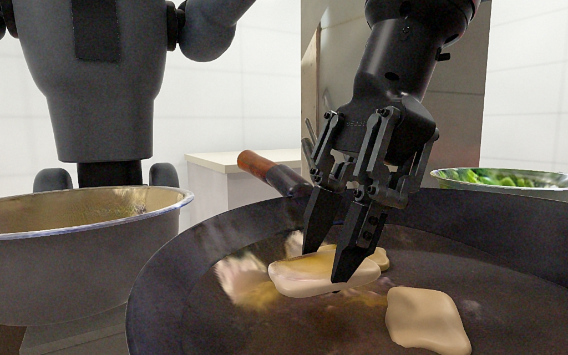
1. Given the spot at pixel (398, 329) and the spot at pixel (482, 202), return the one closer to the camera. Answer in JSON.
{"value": "spot at pixel (398, 329)"}
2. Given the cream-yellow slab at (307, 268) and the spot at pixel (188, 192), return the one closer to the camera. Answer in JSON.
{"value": "cream-yellow slab at (307, 268)"}
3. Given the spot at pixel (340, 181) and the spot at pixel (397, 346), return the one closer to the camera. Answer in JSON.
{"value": "spot at pixel (397, 346)"}
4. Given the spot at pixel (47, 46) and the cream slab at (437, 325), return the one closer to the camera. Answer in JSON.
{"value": "cream slab at (437, 325)"}
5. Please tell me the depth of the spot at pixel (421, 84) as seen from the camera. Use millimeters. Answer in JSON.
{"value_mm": 221}
